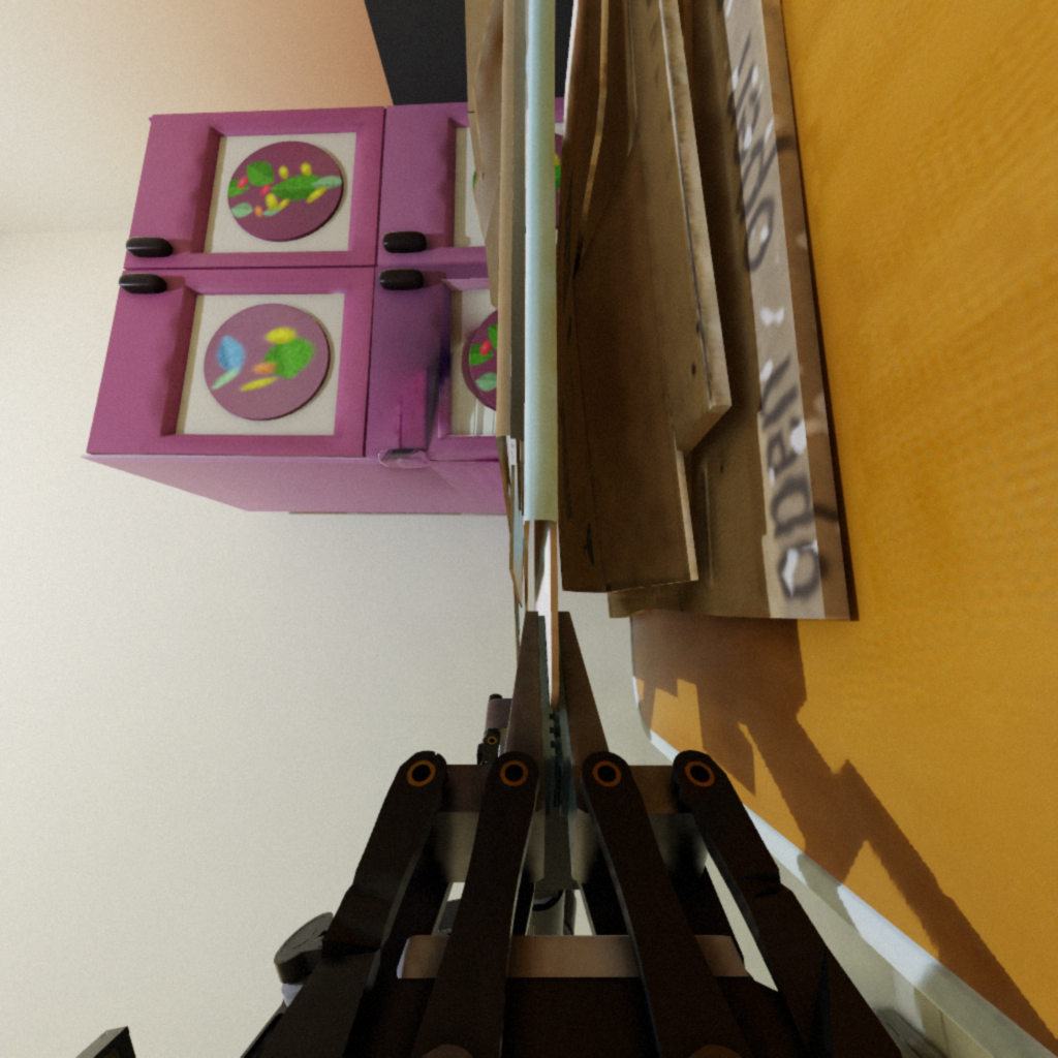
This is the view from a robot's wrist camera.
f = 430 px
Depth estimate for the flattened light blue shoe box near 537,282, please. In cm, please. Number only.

13.1

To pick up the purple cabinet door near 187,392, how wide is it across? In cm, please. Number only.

53.3

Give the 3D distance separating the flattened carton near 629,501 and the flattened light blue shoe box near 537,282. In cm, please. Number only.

10.4

